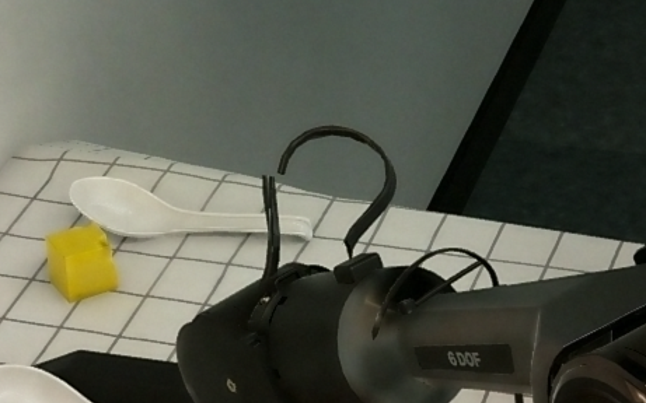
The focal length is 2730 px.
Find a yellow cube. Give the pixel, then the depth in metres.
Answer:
(67,267), 1.725 metres

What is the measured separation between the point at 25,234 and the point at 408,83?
1.203 metres

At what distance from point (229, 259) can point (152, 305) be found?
0.070 metres

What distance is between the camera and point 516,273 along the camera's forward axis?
5.730 feet

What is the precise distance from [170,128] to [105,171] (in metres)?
0.353

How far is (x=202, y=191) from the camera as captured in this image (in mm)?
1849

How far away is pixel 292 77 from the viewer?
8.338 ft

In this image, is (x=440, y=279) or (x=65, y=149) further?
(x=65, y=149)

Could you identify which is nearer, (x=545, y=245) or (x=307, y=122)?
(x=545, y=245)

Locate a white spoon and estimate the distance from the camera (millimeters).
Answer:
(110, 211), 1810 millimeters

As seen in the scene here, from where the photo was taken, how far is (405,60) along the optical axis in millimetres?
2948

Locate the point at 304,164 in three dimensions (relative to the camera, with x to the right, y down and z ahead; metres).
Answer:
(-0.017, -0.036, 2.616)

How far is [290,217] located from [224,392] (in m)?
0.712

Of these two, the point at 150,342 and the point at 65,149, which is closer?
the point at 150,342

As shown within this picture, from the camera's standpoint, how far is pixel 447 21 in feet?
10.219

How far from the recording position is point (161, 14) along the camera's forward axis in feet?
7.121

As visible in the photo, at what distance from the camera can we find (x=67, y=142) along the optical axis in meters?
1.991

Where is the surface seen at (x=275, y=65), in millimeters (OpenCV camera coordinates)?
(-43, -125, 2485)

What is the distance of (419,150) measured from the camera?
3056mm
